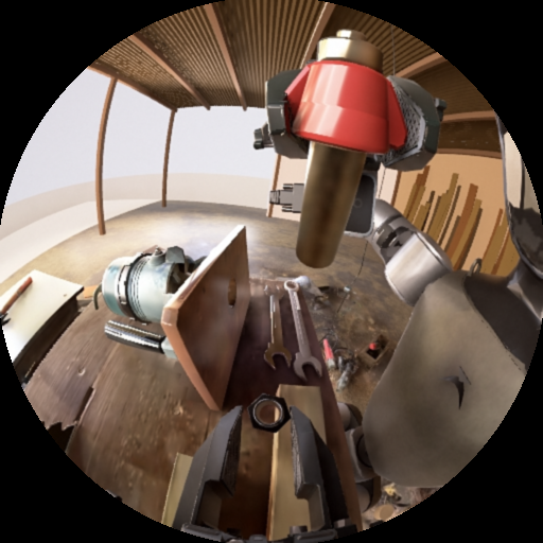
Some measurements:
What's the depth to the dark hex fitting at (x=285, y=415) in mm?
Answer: Around 82 mm
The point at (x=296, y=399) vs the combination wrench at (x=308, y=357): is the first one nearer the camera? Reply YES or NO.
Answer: YES
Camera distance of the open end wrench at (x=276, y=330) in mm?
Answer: Around 339 mm
